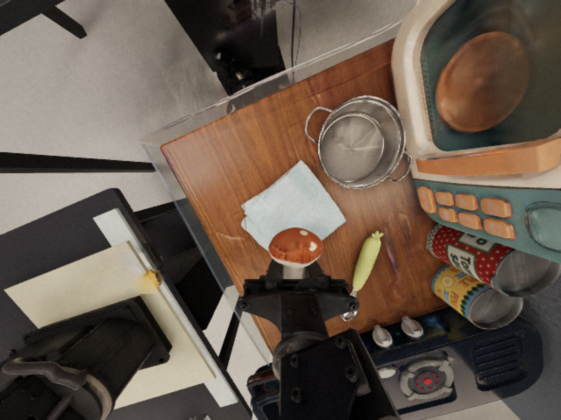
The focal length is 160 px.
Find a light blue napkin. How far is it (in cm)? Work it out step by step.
Pixel: (315, 214)
Endpoints: (256, 241), (325, 190)
Apparent span = sqrt((325 - 256)^2 + (241 - 190)^2) = 86 px
Actual span: about 12.4 cm
Distance = focal length * actual span / apparent span = 160 * 12.4 / 86 = 23.1 cm
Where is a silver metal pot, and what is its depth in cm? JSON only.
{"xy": [365, 126], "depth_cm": 21.2}
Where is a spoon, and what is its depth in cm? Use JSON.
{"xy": [361, 272], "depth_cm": 24.4}
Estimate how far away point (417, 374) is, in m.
0.251
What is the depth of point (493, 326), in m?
0.219
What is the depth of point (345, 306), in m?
0.139
